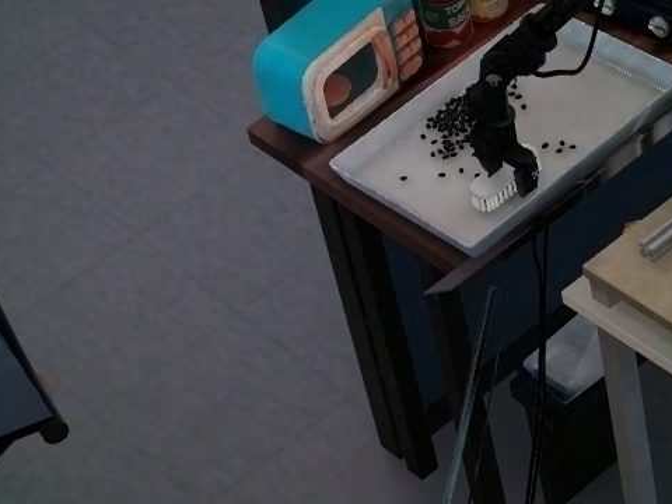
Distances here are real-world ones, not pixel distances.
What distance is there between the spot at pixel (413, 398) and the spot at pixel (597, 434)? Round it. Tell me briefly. I get 0.3 meters.
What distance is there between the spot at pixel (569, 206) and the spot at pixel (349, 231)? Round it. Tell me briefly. I get 0.4 meters.
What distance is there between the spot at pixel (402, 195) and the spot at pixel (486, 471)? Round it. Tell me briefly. I get 0.6 meters.
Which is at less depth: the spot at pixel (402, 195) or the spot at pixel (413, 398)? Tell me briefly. The spot at pixel (402, 195), I think.
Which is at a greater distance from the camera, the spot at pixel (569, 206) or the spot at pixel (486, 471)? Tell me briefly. the spot at pixel (486, 471)
